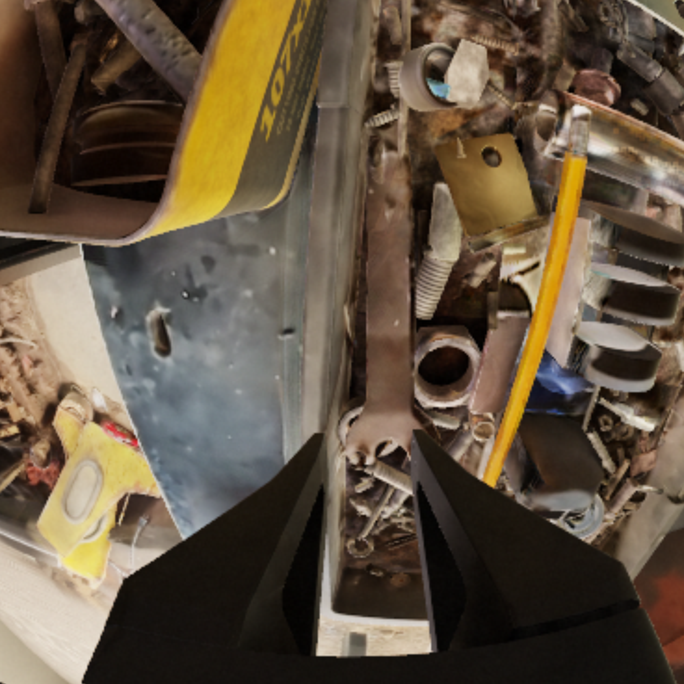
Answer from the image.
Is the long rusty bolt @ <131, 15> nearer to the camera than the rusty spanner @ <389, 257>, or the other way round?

the long rusty bolt

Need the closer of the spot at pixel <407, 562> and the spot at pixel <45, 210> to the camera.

the spot at pixel <45, 210>

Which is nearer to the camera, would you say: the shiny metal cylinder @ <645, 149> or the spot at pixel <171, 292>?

the shiny metal cylinder @ <645, 149>

